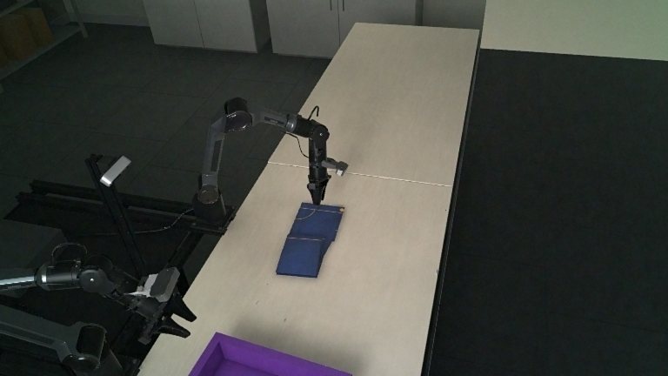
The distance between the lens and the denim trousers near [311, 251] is 5 feet.
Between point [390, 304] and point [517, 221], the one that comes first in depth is point [390, 304].
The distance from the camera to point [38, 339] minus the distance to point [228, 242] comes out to -2 feet.
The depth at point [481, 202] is 9 feet.
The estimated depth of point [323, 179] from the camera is 5 feet.
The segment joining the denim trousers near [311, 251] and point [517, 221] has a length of 5 feet.
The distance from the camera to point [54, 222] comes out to 6 feet.
